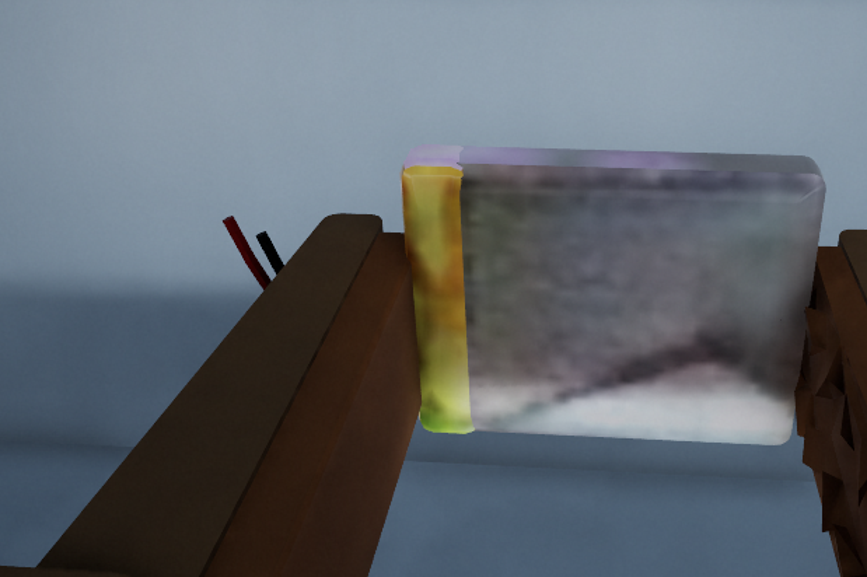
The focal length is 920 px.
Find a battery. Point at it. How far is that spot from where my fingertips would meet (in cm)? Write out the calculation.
Where the fingertips would meet: pixel (605, 307), depth: about 6.7 cm
Battery: pixel (677, 332), depth: about 6.2 cm
Forward = object depth - fingertip depth = 6.2 - 6.7 = -0.5 cm
Right of the fingertips: about 0.5 cm
Down from the fingertips: about 0.1 cm
Total distance = sqrt(forward^2 + right^2 + down^2) = sqrt((-0.5)^2 + 0.5^2 + 0.1^2) = 0.7 cm
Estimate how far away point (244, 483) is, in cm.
4.2
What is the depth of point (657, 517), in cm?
14.3
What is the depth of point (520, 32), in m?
0.121
